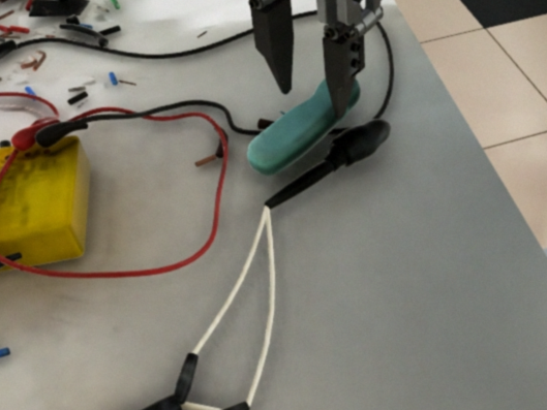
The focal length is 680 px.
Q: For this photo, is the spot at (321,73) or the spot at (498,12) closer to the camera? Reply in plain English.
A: The spot at (321,73) is nearer.
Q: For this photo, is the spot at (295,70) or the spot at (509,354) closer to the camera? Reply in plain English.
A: The spot at (509,354) is nearer.
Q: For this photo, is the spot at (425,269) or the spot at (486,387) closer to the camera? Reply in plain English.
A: The spot at (486,387) is nearer.
